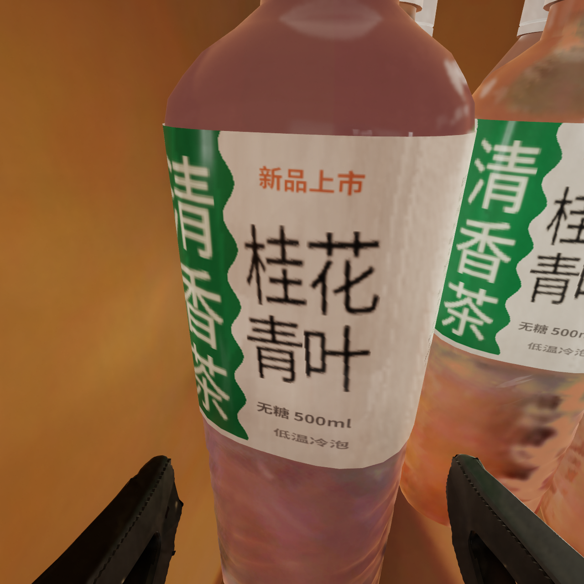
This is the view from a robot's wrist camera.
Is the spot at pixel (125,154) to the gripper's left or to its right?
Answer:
Left.
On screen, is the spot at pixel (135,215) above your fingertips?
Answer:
Yep.
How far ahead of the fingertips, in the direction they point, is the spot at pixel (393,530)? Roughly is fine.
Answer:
4 cm.
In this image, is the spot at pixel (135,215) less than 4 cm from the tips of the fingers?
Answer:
Nope.
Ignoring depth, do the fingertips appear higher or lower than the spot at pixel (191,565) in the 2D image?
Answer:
Higher.
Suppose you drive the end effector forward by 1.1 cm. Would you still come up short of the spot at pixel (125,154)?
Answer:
Yep.
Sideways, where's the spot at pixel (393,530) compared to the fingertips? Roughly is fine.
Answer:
Right 4 cm.
